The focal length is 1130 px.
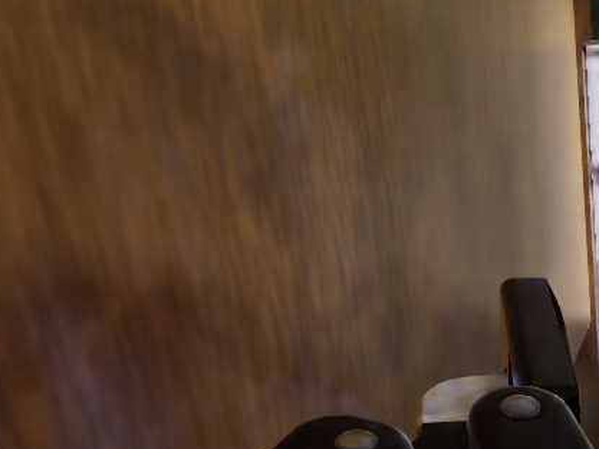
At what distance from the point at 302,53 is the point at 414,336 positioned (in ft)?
0.23

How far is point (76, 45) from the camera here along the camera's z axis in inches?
4.77

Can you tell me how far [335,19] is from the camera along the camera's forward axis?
0.591ft

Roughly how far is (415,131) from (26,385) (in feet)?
0.38

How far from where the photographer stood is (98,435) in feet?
0.41

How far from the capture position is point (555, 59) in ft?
1.05

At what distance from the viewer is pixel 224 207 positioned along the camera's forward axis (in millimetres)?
150

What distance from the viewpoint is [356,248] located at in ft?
0.62

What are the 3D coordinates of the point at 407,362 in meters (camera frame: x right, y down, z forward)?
(0.021, 0.026, 0.214)

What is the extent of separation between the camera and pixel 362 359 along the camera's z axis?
0.19 meters

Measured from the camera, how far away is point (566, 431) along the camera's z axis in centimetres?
11.5

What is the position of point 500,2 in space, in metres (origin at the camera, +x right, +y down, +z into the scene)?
(0.048, -0.053, 0.267)

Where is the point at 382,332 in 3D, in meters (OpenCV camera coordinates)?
(0.015, 0.019, 0.202)

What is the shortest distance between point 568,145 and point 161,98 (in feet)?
0.74

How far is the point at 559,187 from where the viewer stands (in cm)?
33.0

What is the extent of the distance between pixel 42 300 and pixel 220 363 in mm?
38
